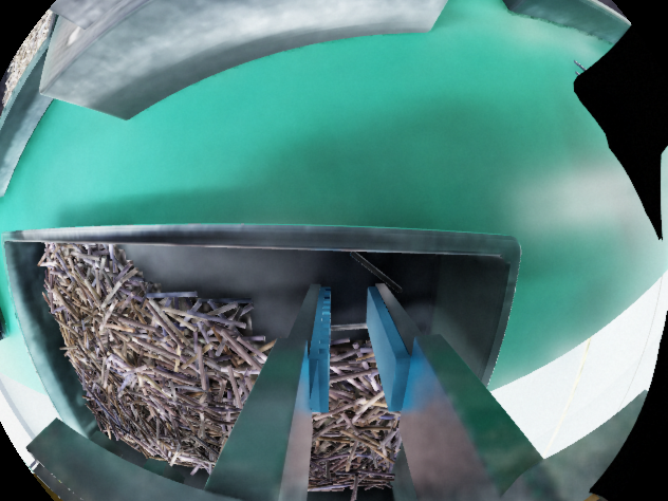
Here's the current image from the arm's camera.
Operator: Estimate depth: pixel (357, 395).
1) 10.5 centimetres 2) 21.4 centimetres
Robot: 1) 10.5 centimetres
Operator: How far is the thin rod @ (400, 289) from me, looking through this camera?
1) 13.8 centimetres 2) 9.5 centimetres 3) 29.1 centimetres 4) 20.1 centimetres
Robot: 2) 9.5 centimetres
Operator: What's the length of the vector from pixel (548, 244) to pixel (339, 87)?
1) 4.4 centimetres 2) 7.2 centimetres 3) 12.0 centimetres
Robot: 3) 12.0 centimetres
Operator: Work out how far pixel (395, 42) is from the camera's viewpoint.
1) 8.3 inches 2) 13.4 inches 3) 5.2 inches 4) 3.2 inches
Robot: 4) 3.2 inches
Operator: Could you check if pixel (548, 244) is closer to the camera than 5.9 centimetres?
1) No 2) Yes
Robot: 1) No
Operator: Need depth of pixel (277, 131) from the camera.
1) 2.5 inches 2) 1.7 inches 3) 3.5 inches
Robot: 3) 3.5 inches
